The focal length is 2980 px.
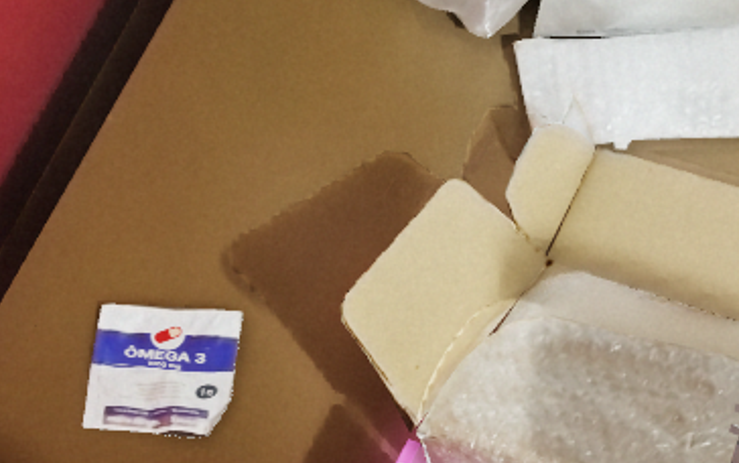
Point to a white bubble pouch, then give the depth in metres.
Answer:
[658, 86], 1.853 metres

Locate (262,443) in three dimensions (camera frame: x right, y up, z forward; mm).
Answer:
(-64, -127, 1777)

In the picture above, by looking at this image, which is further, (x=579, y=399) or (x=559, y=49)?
(x=559, y=49)

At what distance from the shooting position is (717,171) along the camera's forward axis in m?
1.83

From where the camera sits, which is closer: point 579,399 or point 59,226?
point 579,399

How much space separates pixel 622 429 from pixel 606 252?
17.1 cm

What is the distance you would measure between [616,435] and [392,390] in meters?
0.13

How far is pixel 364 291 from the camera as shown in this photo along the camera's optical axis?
5.507ft

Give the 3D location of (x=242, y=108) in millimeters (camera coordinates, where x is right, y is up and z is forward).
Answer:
(-81, 79, 1913)

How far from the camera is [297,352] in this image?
5.932 ft

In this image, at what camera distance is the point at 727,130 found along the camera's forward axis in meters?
1.84

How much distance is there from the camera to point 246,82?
1.92 meters

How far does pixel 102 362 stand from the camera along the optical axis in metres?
1.82

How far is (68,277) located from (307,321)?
0.16 metres

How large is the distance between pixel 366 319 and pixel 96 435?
0.22m

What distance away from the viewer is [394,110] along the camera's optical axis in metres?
1.89

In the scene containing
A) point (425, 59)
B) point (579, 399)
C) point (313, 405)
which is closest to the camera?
point (579, 399)

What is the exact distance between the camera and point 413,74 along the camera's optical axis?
1908 millimetres
